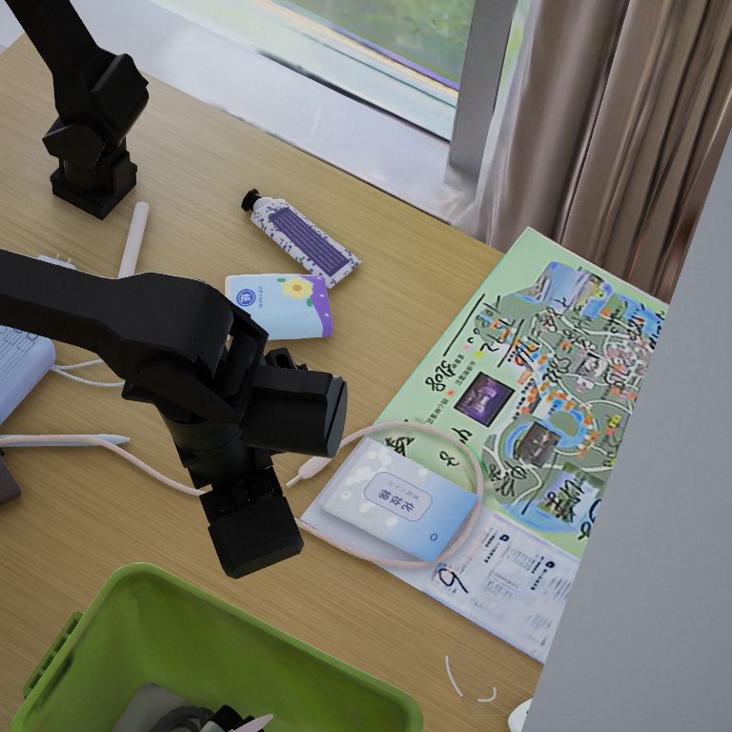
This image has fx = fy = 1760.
**Question:** Could you check which is nearer to the camera, the white purple tube at column 326, row 255 or the point at column 66, row 338?
**Answer:** point at column 66, row 338

**Question:** From the camera's point of view, is the point at column 61, row 188 or the point at column 234, row 509 farther away?
**Answer:** point at column 61, row 188

**Question:** depth of the point at column 497, row 554
(in m)
**Answer:** 1.57

**Question:** In the actual world, the cotton pad pack at column 393, row 511 is how far from the pink charging cable at column 478, row 471? (in m)
**Answer:** 0.09

**Question:** Please estimate how far the point at column 66, row 338 lies from the white purple tube at column 326, row 255. (in m)
**Answer:** 0.59

